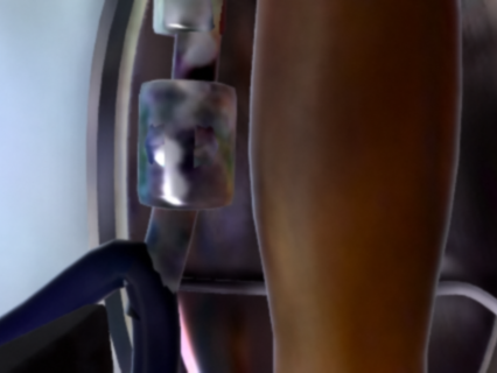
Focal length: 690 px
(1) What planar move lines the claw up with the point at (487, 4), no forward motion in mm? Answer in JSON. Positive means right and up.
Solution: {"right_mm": 45, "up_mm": 37}
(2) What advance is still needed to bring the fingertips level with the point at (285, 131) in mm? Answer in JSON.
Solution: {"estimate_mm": 9}
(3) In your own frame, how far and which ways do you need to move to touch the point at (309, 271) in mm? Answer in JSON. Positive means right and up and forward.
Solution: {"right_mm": -3, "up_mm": 9, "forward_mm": 5}
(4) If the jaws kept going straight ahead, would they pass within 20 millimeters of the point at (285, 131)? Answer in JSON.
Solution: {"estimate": false}
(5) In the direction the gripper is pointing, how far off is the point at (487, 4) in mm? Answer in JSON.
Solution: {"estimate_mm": 93}
